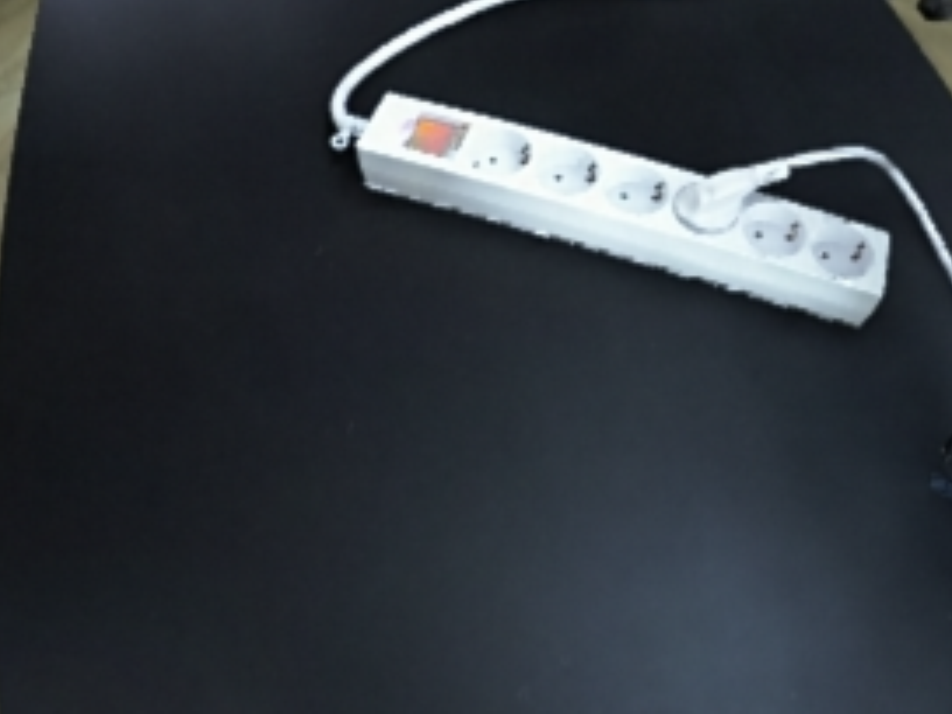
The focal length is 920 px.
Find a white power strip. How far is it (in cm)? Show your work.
Position in the image: (477, 148)
Edges: (340, 124), (885, 282)
Size in pixels = √((885 - 340)² + (282 - 124)²) = 567 px
Real size ≈ 34.8 cm
Depth = focal length · real size / size in pixels = 920 · 34.8 / 567 = 56.5 cm
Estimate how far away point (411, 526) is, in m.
0.46
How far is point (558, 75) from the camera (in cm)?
62.5
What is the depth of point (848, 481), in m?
0.48
